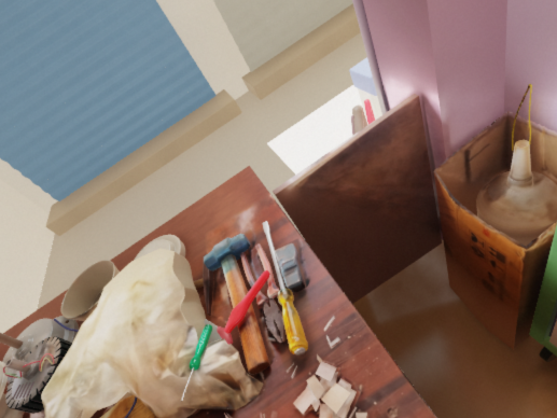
Question: The yellow handled screwdriver located at (294, 325) vs point (153, 242): is the first one nearer the camera? Reply YES or NO.
Answer: YES

Question: At what distance from the camera does the sledge hammer located at (227, 260) appear? Tell me briefly.
Answer: Roughly 650 millimeters from the viewpoint.

Question: Checking: how far is the sledge hammer located at (227, 260) from the yellow handled screwdriver located at (294, 325)? Answer in a sentence.
Answer: My estimate is 210 millimeters.

Question: Point (450, 219) is further than the translucent plastic bag located at (98, 367) by how much? Tell me briefly.
Answer: Roughly 399 millimeters.

